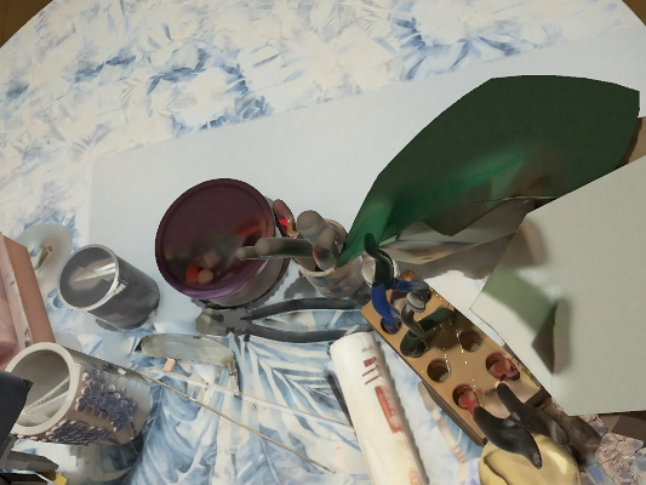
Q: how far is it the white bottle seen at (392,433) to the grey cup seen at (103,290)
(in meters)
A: 0.418
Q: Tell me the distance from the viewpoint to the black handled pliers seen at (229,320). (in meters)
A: 0.750
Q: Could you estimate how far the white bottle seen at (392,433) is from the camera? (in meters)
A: 0.621
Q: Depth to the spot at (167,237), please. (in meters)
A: 0.738
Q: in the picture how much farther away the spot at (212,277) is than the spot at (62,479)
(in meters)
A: 0.137
